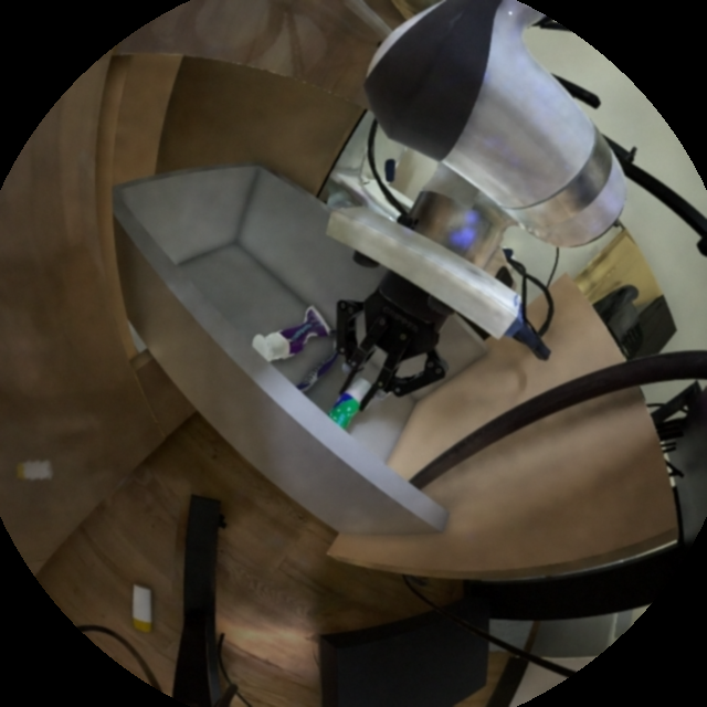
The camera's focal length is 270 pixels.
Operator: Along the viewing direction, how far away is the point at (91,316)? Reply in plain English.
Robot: Maybe 13.8 cm.
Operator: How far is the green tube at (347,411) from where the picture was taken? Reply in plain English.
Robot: Close to 28.5 cm.
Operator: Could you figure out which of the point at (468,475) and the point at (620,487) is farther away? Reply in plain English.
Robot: The point at (468,475), by depth.
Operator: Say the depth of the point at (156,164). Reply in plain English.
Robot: Somewhere near 43.6 cm.
